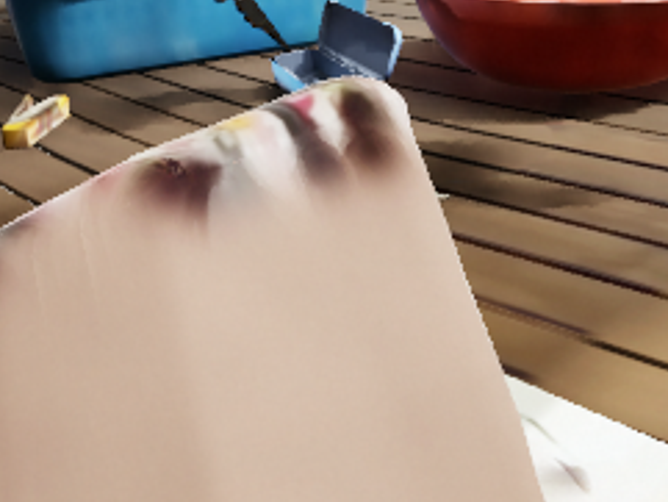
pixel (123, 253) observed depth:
44.2 centimeters
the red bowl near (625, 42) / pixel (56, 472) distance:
62.8 centimeters
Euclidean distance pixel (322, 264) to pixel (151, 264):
7.0 centimeters
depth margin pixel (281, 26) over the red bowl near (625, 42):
25.7 centimeters
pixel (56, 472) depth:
40.9 centimeters
